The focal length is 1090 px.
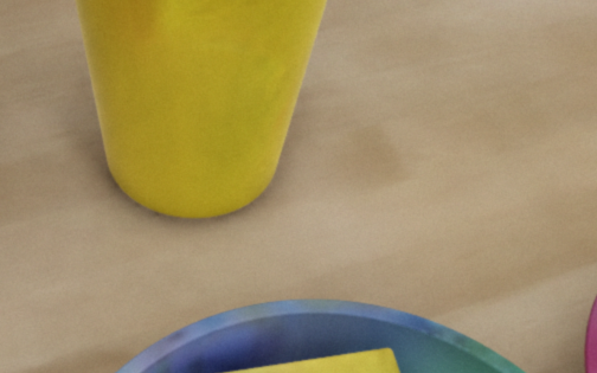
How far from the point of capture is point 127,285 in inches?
12.82

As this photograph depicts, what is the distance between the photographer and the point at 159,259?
1.094ft

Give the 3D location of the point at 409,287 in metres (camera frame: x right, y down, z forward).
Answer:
(0.033, 0.030, 0.337)

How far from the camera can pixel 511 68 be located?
0.412 m

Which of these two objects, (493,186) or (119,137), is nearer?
(119,137)

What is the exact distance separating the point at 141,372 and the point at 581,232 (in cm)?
17.9

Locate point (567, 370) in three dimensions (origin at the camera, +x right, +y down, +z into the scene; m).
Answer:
(0.077, 0.052, 0.323)

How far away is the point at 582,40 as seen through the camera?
0.427 m

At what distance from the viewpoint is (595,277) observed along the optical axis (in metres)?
0.348

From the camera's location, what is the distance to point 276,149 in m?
0.339

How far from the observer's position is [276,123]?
1.061 ft

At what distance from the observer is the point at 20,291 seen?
12.59 inches

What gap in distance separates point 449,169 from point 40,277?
0.140 meters

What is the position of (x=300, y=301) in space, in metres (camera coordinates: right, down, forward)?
(0.000, 0.026, 0.250)

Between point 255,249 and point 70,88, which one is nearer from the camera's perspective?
point 255,249

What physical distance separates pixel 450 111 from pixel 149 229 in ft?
0.392

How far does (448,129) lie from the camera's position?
386 mm

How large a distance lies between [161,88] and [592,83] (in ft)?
0.611

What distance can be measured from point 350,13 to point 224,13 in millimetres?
160

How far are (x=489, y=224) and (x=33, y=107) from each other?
0.158m
